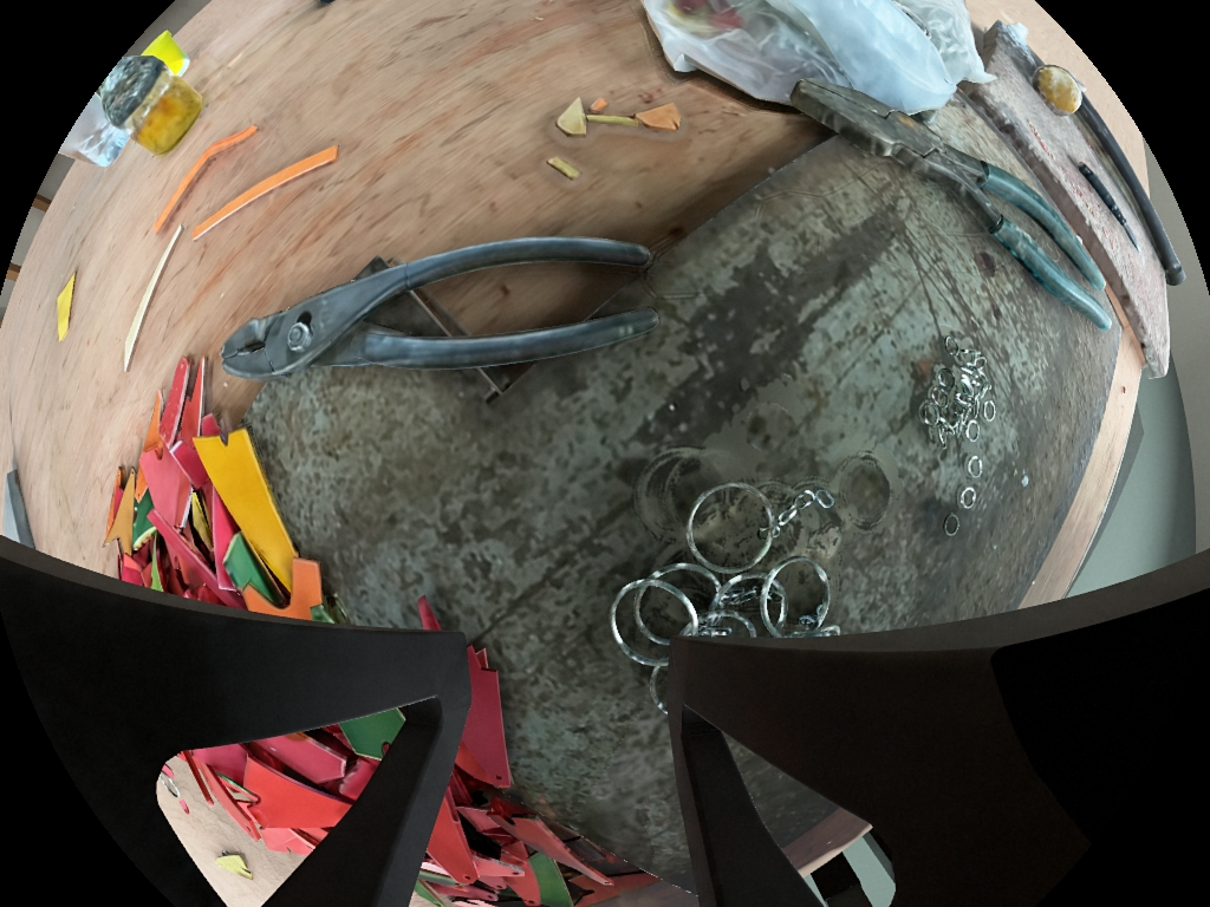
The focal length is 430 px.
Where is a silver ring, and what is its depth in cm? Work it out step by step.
Position in the image: (761, 498)
Endpoints: (697, 559), (762, 494)
Span in the image = sqrt((762 - 697)^2 + (559 - 494)^2) = 92 px
Real span ≈ 2.7 cm
Depth = focal length * real span / span in the image = 430 * 2.7 / 92 = 12.6 cm
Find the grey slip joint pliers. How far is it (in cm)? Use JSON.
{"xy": [320, 323], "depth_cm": 11.7}
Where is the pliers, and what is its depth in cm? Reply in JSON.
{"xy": [858, 119], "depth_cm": 11.4}
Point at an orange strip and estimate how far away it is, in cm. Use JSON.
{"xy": [232, 207], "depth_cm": 14.1}
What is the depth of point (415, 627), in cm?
12.3
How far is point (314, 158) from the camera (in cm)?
14.1
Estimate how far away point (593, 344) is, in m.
0.119
